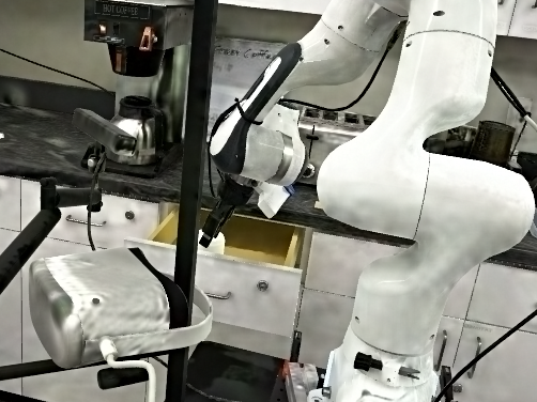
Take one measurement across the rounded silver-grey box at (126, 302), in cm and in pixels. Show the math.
Real size ≈ 23.1 cm
Opposite edges: (31, 316), (204, 292)
Size in the image = √((204 - 31)² + (316 - 292)²) = 175 px
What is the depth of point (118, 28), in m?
1.481
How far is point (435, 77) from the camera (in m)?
0.703
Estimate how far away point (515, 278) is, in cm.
140.2
